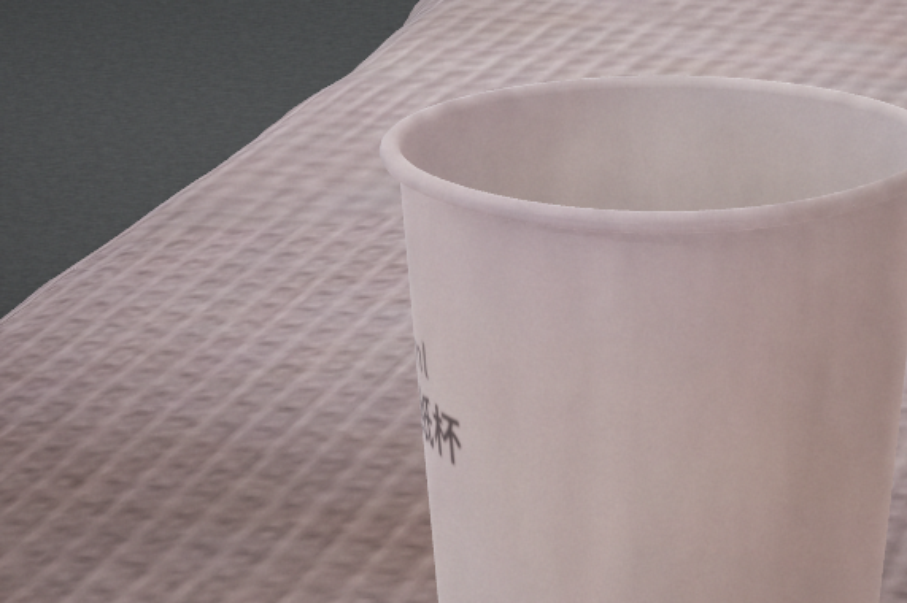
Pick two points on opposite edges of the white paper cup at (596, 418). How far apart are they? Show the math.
True size ≈ 6.2 cm
Endpoints: (421, 418), (898, 418)
Apparent size = 898 - 421 = 477 px
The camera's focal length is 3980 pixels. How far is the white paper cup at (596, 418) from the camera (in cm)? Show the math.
Depth = focal length * true size / apparent size = 3980 * 6.2 / 477 = 51.7 cm
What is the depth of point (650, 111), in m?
0.558
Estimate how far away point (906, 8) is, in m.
1.013
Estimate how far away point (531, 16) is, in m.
1.001
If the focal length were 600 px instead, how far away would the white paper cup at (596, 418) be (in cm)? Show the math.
Depth = focal length * true size / apparent size = 600 * 6.2 / 477 = 7.8 cm
